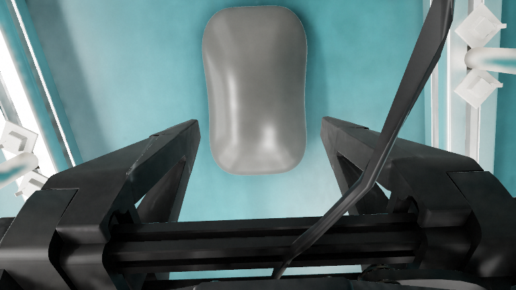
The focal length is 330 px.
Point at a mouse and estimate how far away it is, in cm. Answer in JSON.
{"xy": [246, 110], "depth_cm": 18.9}
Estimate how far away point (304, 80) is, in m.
0.200
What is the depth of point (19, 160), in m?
0.191
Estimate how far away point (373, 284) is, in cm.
6.3
